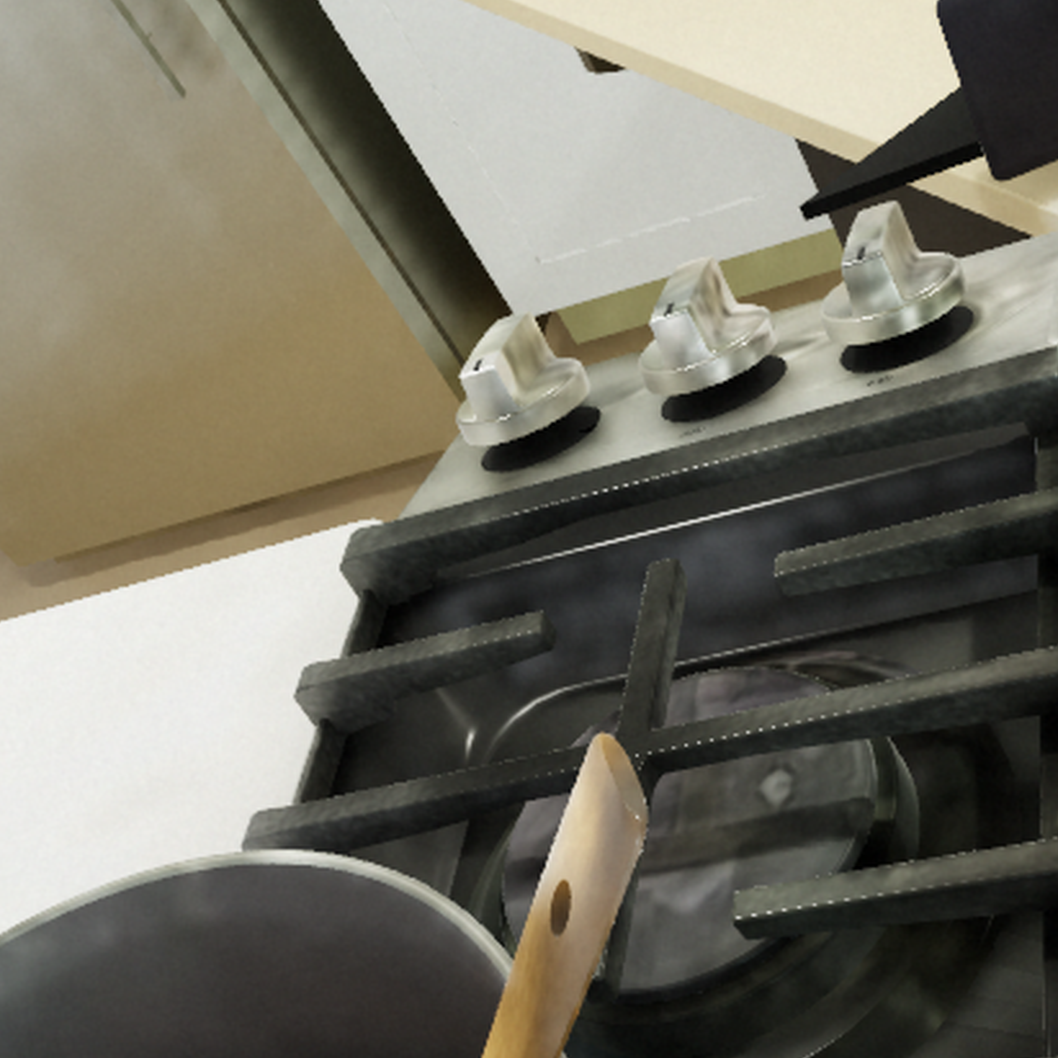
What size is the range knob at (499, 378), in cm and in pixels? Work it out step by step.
Actual size ≈ 3.7 cm
Opposite edges: (473, 352), (545, 424)
Apparent size = √((545 - 473)² + (424 - 352)²) = 102 px
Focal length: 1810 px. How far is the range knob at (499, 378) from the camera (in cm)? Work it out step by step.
Depth = focal length · actual size / apparent size = 1810 · 3.7 / 102 = 65.7 cm
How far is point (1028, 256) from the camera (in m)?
0.658
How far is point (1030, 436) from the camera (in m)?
0.546
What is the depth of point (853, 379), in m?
0.618
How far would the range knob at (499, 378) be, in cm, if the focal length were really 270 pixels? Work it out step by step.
Depth = focal length · actual size / apparent size = 270 · 3.7 / 102 = 9.8 cm
